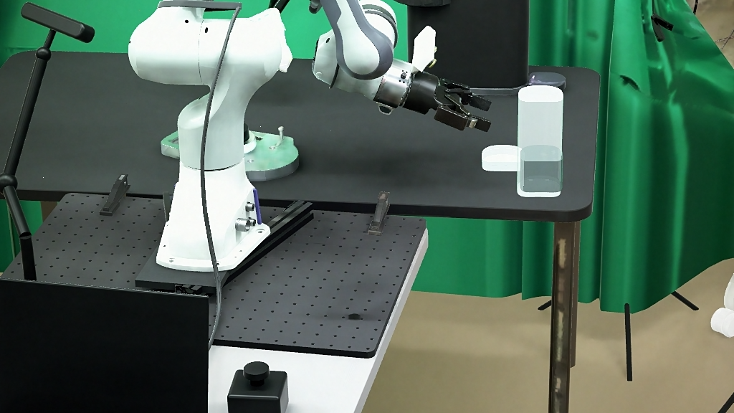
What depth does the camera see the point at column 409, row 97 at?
Approximately 3.42 m
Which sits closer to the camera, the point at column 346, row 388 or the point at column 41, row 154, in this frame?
The point at column 346, row 388
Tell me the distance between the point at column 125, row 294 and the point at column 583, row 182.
Approximately 1.12 m
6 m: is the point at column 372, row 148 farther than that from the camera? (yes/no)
No
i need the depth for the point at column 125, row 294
Approximately 2.70 m
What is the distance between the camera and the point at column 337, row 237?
Approximately 3.31 m
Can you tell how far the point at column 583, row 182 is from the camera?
Approximately 3.51 m
